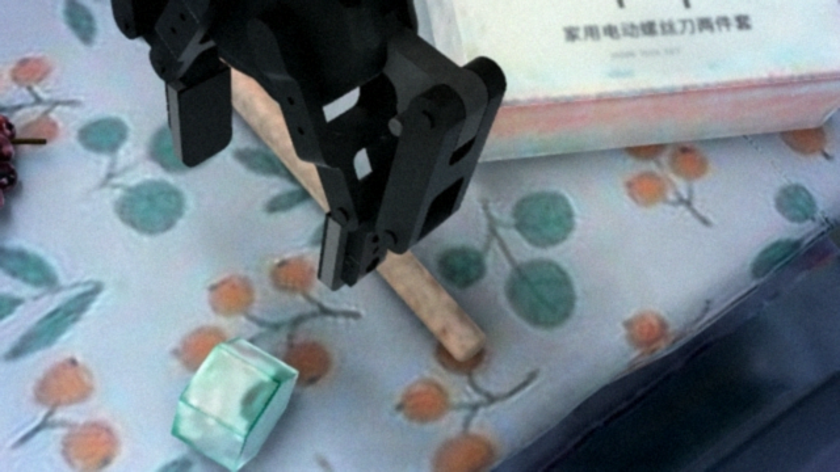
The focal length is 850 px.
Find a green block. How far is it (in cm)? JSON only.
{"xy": [215, 451], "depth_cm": 33.3}
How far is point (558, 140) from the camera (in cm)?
42.4
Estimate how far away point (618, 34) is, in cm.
40.8
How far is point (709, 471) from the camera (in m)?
0.630
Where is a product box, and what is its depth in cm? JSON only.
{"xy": [576, 130], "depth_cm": 41.7}
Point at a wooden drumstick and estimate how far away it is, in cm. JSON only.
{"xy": [457, 331], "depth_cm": 37.5}
